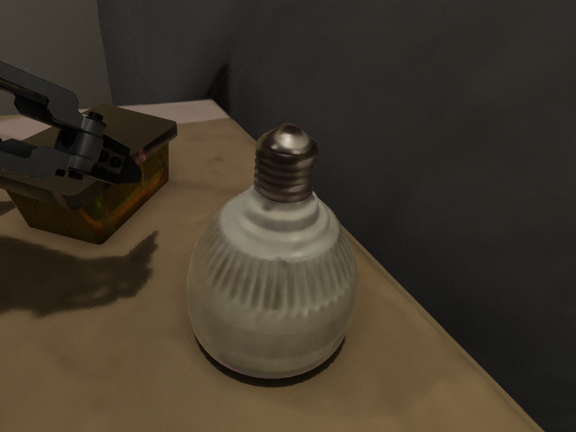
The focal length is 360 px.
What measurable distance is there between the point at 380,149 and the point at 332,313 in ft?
0.538

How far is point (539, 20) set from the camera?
0.174m

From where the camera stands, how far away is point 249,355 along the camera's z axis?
0.156m

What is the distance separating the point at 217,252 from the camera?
153 millimetres

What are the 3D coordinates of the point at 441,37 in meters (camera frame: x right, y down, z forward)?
(0.094, -0.109, 0.219)

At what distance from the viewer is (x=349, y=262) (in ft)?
0.546

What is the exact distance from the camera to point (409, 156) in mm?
257

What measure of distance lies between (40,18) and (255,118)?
1533 mm

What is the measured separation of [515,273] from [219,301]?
0.172 meters

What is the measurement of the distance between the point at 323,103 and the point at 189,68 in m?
0.393

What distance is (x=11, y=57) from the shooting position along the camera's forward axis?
1459 mm

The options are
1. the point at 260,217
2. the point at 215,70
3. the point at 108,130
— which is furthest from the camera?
the point at 215,70

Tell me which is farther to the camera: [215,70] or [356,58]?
[215,70]

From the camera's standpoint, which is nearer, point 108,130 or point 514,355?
point 514,355

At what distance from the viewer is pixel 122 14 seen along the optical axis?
1.054m

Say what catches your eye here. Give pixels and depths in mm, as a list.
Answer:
- large white light bulb (256, 313): 146 mm

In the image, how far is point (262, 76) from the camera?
0.409 metres

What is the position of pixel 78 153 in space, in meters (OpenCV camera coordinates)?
(-0.083, -0.025, 0.141)
